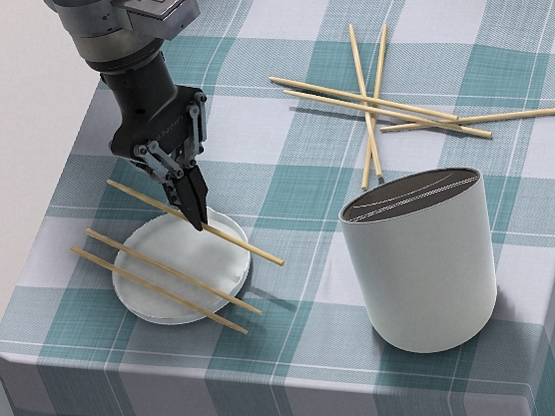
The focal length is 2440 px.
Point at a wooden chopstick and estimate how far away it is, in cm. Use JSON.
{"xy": [205, 227], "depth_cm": 207.8}
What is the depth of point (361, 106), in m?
2.169
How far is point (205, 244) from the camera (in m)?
2.117
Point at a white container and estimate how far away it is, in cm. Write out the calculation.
Location: (394, 228)
Opposite edges: (404, 175), (455, 347)
Apparent span = sqrt((455 - 404)**2 + (347 - 175)**2) = 179 px
Real span ~ 14.5 cm
Distance from the camera = focal length * real span / apparent span = 2440 * 14.5 / 179 = 197.7 cm
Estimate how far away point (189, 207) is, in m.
2.056
